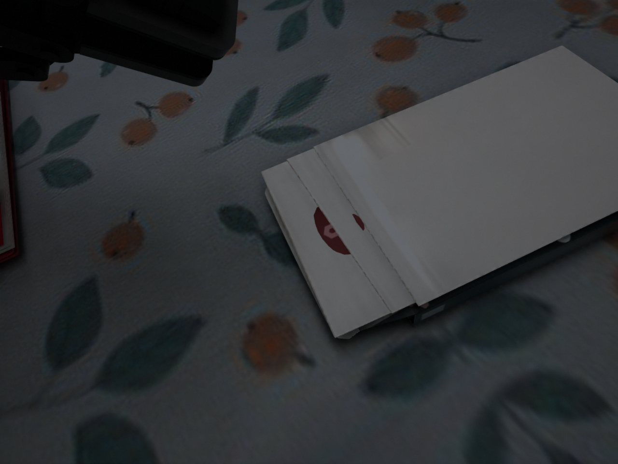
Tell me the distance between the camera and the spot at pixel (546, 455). 14.8 cm
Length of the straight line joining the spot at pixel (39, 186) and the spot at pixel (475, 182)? 23.8 cm
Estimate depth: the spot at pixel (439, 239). 17.7 cm
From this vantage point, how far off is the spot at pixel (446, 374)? 16.7 cm
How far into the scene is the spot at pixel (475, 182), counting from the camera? 18.9 cm
